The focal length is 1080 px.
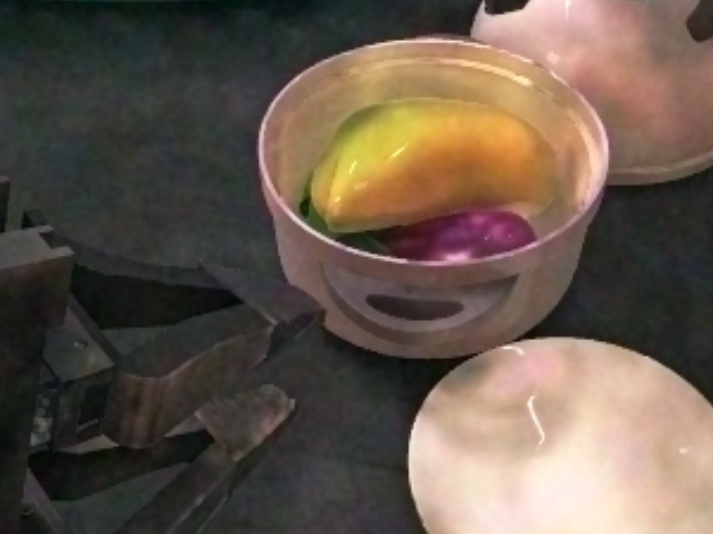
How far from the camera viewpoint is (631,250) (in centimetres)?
40.7

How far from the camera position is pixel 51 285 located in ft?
0.600

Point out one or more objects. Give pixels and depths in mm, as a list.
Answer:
- yellow-green fruit (367, 162): 350 mm
- white plate (562, 471): 340 mm

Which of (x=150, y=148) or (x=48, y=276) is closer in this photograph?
(x=48, y=276)

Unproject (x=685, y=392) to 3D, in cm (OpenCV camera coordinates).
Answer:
(10.4, 4.0, 34.5)

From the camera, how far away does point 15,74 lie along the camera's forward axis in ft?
1.602

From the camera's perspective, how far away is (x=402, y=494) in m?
0.338

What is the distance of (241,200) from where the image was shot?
0.429 m

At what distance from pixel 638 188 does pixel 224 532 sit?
0.698 ft

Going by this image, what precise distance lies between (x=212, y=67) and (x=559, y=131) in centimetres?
17.5

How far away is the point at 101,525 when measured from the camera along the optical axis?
0.333 meters

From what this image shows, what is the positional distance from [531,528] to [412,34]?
0.259 metres

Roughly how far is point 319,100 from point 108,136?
0.358 ft

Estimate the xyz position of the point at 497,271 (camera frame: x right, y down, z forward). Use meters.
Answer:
(0.043, 0.001, 0.330)

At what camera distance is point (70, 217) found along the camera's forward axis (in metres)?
0.425

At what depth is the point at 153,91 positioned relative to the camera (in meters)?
0.478
